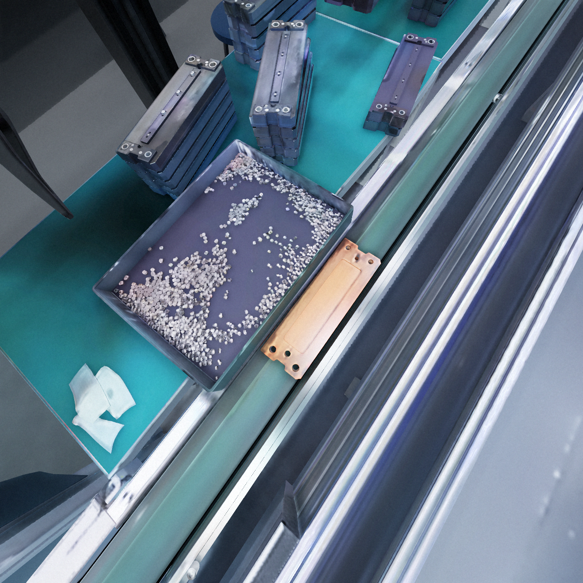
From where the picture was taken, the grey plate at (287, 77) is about 24.2 cm away.
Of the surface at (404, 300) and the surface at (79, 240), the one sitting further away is the surface at (404, 300).
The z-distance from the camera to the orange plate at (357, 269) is 23.8 cm.
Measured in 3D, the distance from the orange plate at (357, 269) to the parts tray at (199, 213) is 21.7 cm.
